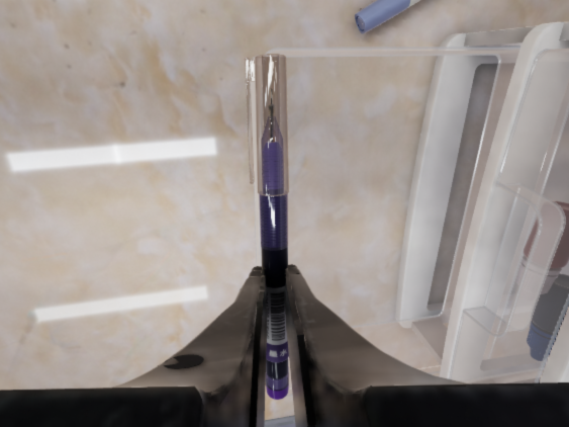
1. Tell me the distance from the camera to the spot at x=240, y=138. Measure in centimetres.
Around 22.7cm
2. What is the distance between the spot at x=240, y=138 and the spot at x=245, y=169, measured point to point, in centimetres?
Around 2.1cm
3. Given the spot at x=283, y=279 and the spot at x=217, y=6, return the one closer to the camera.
The spot at x=283, y=279
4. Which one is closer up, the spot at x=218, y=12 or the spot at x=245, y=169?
The spot at x=218, y=12
